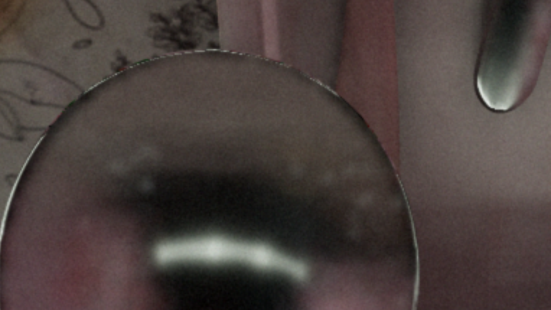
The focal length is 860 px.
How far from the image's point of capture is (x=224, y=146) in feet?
0.249

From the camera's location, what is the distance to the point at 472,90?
18.4 centimetres

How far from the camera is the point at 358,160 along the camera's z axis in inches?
2.86

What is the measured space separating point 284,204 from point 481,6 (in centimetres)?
11.5

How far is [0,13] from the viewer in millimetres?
175

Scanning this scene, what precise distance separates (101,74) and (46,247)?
10.8cm

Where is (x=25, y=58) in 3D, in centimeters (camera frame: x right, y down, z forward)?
(-5.2, -2.0, 17.7)

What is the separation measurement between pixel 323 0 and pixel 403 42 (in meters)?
0.019

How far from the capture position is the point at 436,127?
185mm

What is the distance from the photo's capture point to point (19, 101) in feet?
0.587

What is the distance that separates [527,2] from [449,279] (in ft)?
0.200

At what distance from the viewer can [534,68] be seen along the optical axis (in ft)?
0.590

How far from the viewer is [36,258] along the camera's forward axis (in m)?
0.075

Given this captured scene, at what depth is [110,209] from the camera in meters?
0.078

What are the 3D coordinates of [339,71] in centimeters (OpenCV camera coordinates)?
(1.3, -1.7, 17.8)

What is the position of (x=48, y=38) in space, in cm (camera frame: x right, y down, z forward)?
(-4.7, -2.4, 17.7)
